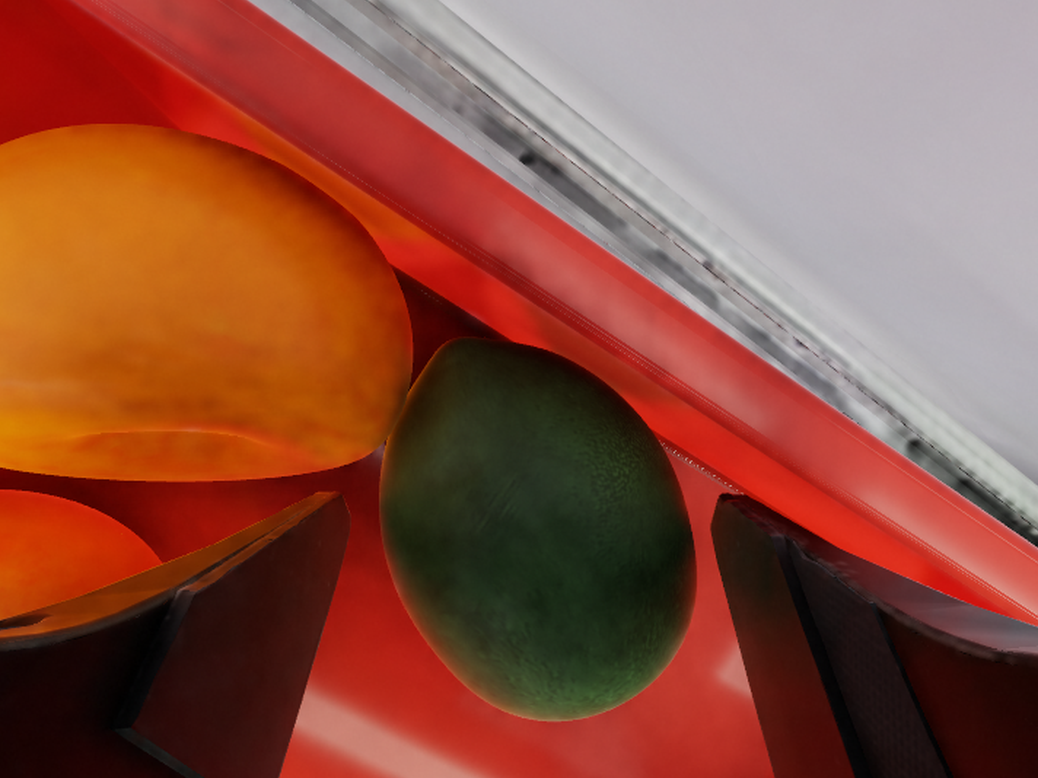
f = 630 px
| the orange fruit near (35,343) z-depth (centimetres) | 8.1 |
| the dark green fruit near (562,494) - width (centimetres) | 6.3 |
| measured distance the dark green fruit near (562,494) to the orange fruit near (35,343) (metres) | 0.080 |
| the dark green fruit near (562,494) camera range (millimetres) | 114 |
